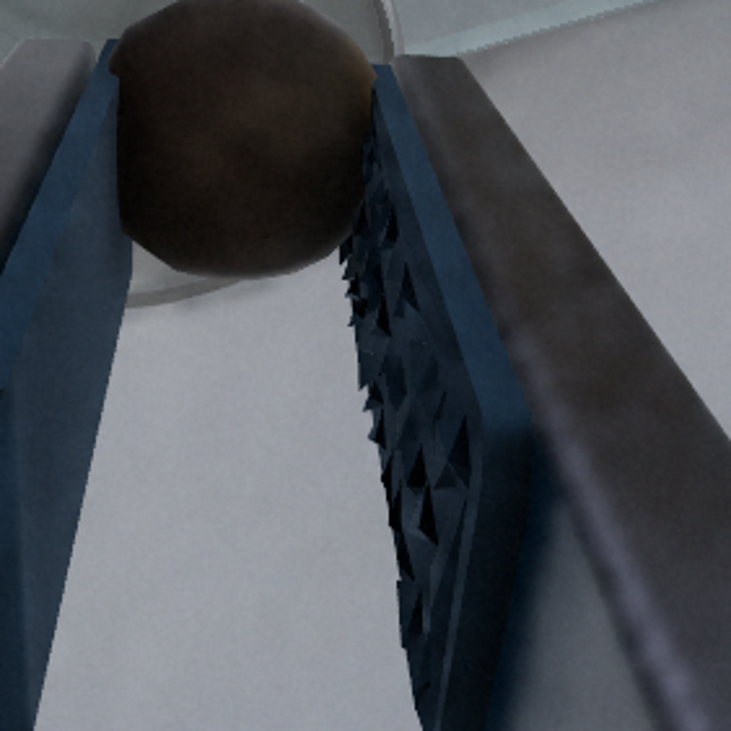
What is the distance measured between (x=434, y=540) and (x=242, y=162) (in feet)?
0.114

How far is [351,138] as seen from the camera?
0.267ft

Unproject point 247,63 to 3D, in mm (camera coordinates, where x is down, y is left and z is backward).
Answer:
(-21, 8, -77)

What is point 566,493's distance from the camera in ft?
0.137

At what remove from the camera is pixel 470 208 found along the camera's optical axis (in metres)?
0.063

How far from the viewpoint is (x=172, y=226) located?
0.081 metres

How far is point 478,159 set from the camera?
70 millimetres

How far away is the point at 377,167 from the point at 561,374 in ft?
0.104

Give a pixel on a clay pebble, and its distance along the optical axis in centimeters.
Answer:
(198,195), 7.9 centimeters

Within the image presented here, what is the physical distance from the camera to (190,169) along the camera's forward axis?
0.078 m

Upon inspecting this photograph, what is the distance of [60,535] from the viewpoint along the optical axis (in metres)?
0.060

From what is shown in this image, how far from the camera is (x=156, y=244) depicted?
0.083 metres

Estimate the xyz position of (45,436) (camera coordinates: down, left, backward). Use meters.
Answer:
(0.003, 0.015, -0.053)
